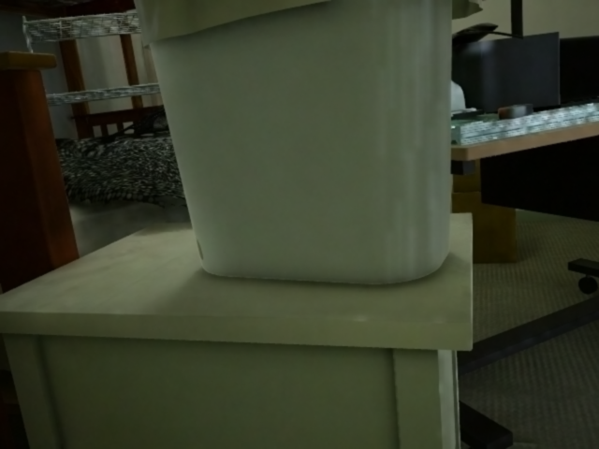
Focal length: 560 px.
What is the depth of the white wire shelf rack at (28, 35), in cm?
162.6
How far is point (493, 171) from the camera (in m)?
1.617
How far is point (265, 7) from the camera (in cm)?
37.5
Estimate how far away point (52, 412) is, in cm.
48.2
